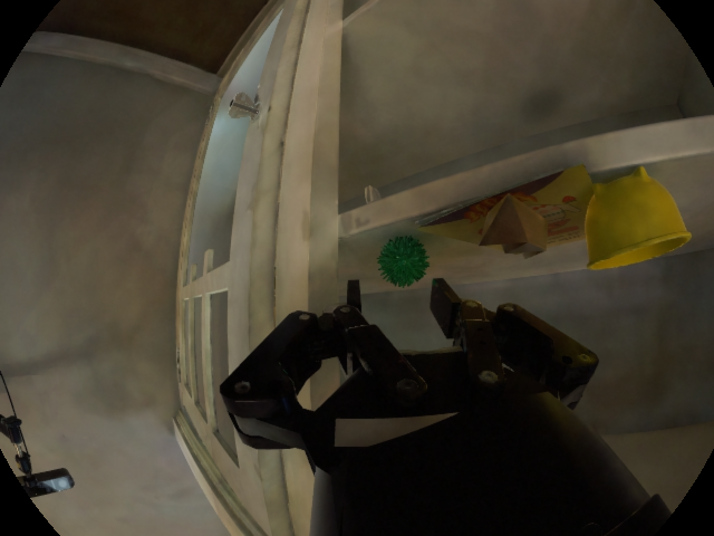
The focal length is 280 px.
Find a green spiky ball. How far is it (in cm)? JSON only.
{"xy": [403, 261], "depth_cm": 18.7}
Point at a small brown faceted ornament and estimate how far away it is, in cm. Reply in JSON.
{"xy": [509, 222], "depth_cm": 11.7}
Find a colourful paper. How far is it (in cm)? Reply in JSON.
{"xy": [567, 218], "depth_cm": 13.8}
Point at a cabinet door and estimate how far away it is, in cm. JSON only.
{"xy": [239, 312], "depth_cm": 20.8}
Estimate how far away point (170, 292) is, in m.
0.559
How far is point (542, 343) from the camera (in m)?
0.095
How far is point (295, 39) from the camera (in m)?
0.254
